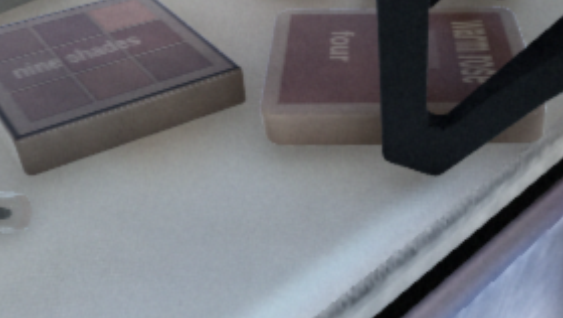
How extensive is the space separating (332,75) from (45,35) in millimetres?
85

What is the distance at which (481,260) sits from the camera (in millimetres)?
185

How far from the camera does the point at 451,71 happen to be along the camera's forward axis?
0.668ft

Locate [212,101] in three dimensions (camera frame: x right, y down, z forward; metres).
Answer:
(-0.017, -0.015, 0.215)

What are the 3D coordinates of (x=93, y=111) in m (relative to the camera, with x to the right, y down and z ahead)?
(-0.044, -0.011, 0.203)

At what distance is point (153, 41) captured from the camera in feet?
0.76

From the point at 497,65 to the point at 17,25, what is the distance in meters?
0.14

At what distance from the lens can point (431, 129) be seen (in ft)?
0.57

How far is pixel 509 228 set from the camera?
0.19m

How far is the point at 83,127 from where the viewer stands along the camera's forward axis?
0.663ft

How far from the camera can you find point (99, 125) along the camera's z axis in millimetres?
204

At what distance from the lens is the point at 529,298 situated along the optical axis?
0.20 m

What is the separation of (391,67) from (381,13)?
1.4cm
